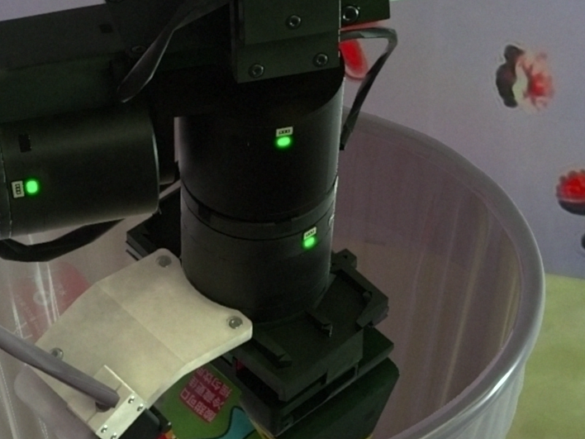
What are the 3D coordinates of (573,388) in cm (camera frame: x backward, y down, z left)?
(-105.9, 9.8, -16.2)

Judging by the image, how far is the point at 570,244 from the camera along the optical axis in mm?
1229

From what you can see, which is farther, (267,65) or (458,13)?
(458,13)

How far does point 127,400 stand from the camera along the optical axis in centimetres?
63.2

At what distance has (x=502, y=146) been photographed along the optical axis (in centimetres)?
120.8

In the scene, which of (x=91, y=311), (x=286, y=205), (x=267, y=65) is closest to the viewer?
(x=267, y=65)

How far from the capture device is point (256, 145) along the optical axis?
612 millimetres

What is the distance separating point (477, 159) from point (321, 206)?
22.88 inches

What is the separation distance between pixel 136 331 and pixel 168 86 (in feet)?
0.345

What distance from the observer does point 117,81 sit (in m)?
0.592

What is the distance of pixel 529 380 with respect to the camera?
1065 millimetres

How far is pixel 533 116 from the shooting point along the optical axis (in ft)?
3.901

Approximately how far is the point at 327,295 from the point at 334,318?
0.038 ft

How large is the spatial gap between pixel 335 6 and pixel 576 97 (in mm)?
623

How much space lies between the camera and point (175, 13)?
1.847 feet

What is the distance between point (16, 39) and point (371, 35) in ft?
0.397

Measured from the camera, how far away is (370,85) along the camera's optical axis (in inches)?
27.11

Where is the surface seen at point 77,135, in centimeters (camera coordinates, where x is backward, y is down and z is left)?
(-59.9, -2.8, 7.1)

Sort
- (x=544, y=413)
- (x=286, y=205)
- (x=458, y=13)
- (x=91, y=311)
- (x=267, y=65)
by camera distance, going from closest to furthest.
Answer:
(x=267, y=65)
(x=286, y=205)
(x=91, y=311)
(x=544, y=413)
(x=458, y=13)

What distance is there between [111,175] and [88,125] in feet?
0.060

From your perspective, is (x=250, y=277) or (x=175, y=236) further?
(x=175, y=236)

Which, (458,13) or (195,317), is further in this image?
(458,13)

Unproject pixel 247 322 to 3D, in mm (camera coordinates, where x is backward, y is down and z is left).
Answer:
(-671, 38, 17)
